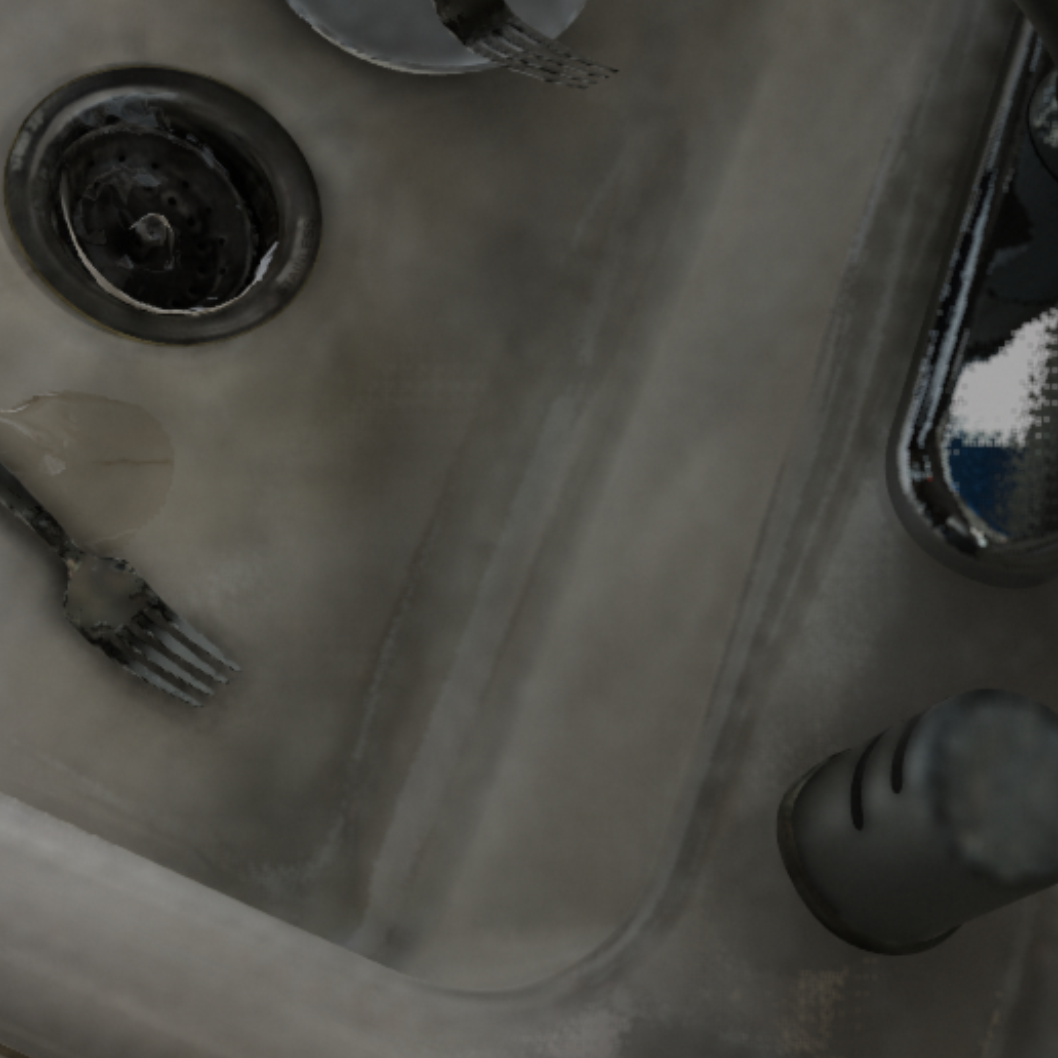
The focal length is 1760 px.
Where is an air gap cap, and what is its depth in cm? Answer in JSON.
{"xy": [917, 837], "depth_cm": 33.4}
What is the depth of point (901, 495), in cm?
41.2
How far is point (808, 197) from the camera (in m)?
0.517
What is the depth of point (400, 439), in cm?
61.5
